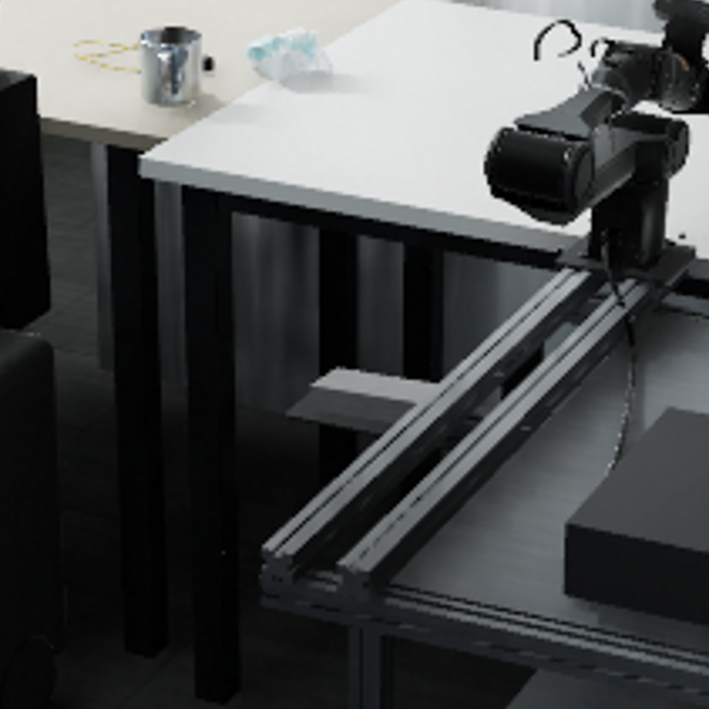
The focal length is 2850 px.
The photo places the steel cup at pixel <179, 45> at a depth of 3.52 m.
Comparing how far the point at <546, 300> and the point at <636, 556> are from the camera, the farther is the point at <546, 300>.
Of the point at <525, 414> and the point at <193, 700>, the more distant from the viewpoint is the point at <193, 700>.
Ranking the point at <344, 646> and the point at <576, 455> by depth, the farther comes out as the point at <344, 646>.
In this image, the depth of the point at <650, 438> is roughly 2.55 m.
The actual distance between the steel cup at pixel <179, 45> and the point at <344, 646> is close to 0.85 m.
